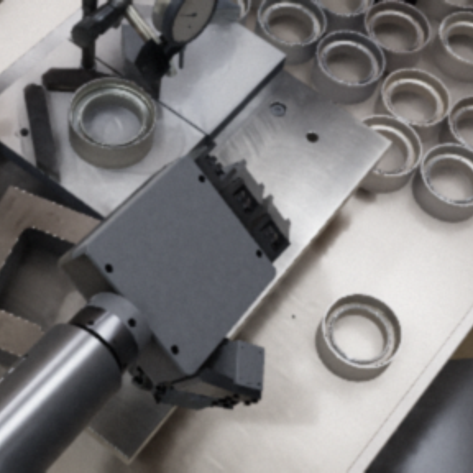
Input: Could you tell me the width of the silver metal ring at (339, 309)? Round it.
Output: 7 cm
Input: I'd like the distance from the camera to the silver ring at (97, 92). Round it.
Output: 80 cm
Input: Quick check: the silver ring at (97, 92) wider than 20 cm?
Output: No
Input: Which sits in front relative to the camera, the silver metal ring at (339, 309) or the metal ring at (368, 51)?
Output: The silver metal ring
